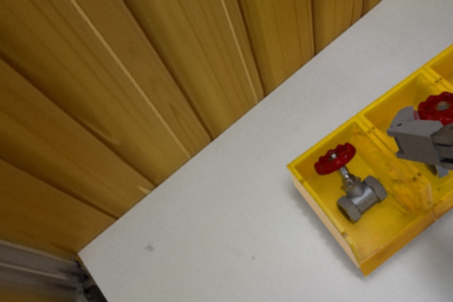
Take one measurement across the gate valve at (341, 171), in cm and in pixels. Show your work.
Physical size ≈ 9.8 cm
Edge pixels: (327, 151), (369, 209)
Size in pixels = sqrt((369 - 327)^2 + (209 - 151)^2) = 72 px
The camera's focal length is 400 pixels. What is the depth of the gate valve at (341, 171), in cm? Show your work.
Depth = focal length * physical size / size in pixels = 400 * 9.8 / 72 = 54.4 cm
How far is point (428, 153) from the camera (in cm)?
39.6
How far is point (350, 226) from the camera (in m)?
0.569
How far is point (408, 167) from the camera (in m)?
0.510
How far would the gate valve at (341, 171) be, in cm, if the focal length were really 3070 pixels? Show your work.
Depth = focal length * physical size / size in pixels = 3070 * 9.8 / 72 = 417.9 cm
